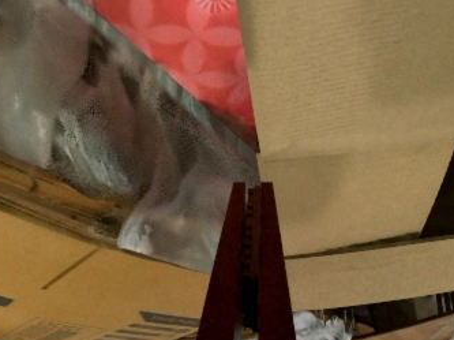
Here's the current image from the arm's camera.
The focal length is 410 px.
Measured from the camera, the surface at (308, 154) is 0.223 meters away.
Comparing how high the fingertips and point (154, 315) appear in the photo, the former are higher.
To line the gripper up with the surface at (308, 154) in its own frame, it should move 0.028 meters to the right and 0.023 meters down.
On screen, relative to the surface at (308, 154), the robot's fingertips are lower.
